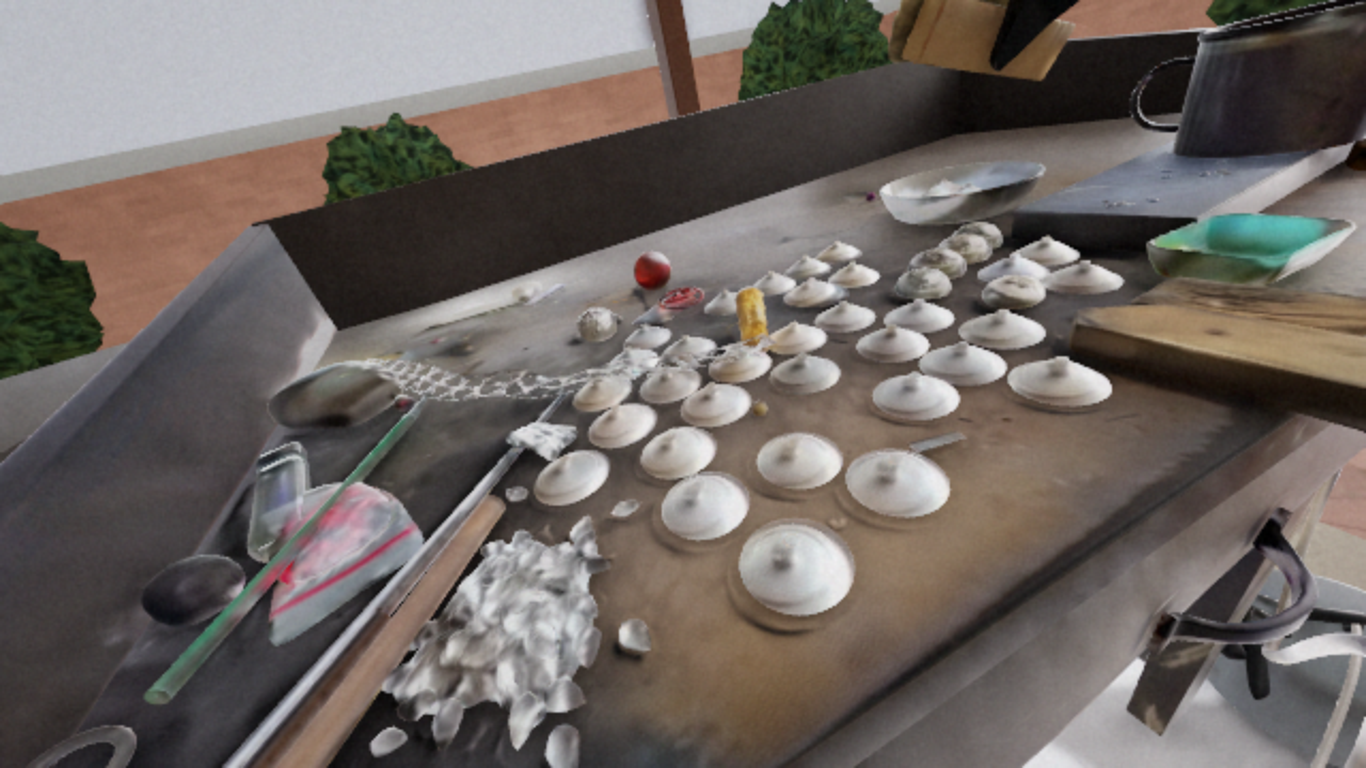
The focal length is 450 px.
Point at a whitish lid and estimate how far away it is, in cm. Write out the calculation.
Position in the image: (562, 489)
Endpoints: (538, 498), (607, 456)
Span in the image = √((607 - 538)² + (498 - 456)²) = 81 px
Real span ≈ 2.8 cm
Depth = focal length × real span / span in the image = 450 × 2.8 / 81 = 15.6 cm
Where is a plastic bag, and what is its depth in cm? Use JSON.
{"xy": [366, 521], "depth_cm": 15.6}
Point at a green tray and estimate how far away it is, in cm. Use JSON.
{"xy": [1256, 261], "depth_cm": 16.3}
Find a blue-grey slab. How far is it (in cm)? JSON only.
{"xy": [1110, 210], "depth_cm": 22.8}
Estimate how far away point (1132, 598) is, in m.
0.177
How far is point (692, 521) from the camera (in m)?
0.130
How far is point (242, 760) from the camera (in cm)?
9.4
